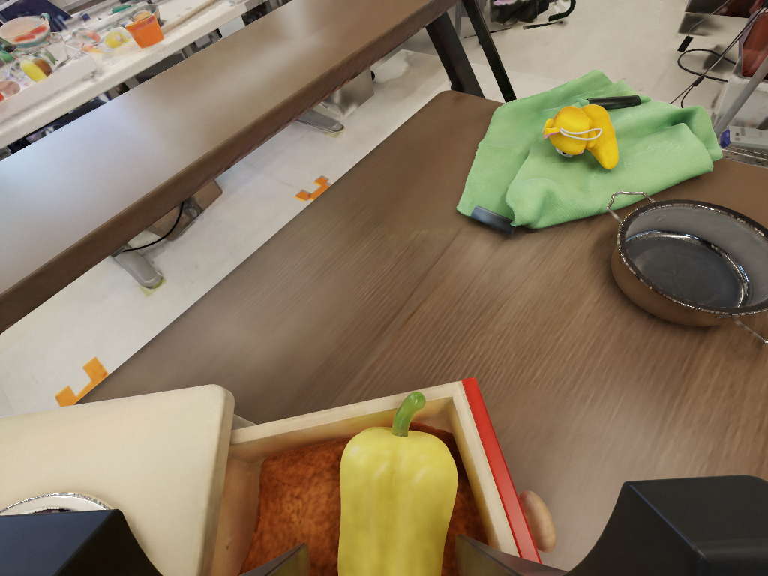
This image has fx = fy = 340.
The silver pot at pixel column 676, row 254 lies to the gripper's right.
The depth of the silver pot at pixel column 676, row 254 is 0.264m.
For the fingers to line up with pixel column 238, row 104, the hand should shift 0.094m to the left.
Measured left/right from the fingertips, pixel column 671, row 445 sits 0.172m to the right.
